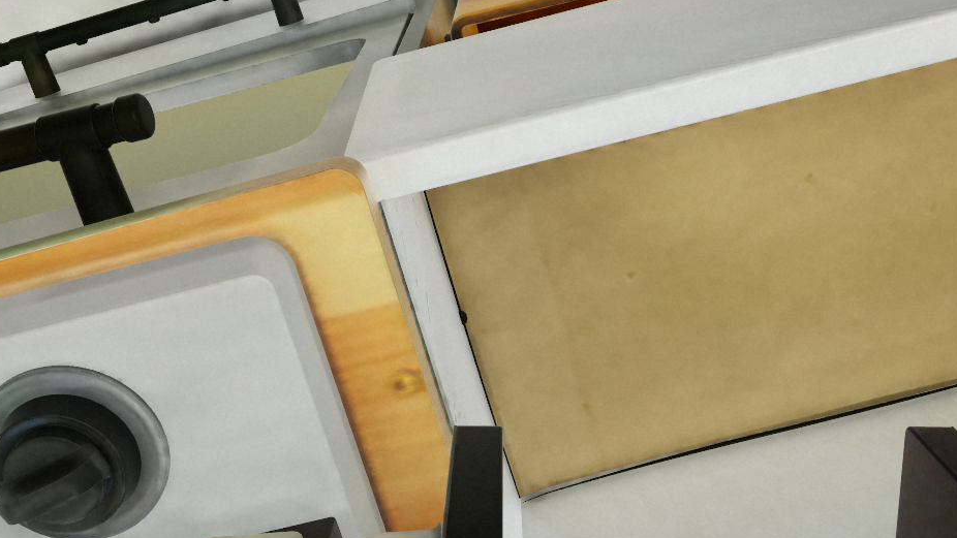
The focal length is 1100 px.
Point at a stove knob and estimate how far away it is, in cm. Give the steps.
Position in the image: (69, 440)
Opposite edges: (65, 394), (65, 533)
Apparent size = 533 - 394 = 139 px
Physical size ~ 3.7 cm
Depth = focal length * physical size / apparent size = 1100 * 3.7 / 139 = 29.3 cm
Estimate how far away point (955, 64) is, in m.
0.354
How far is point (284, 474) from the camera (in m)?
0.287
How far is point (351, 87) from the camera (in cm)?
47.0
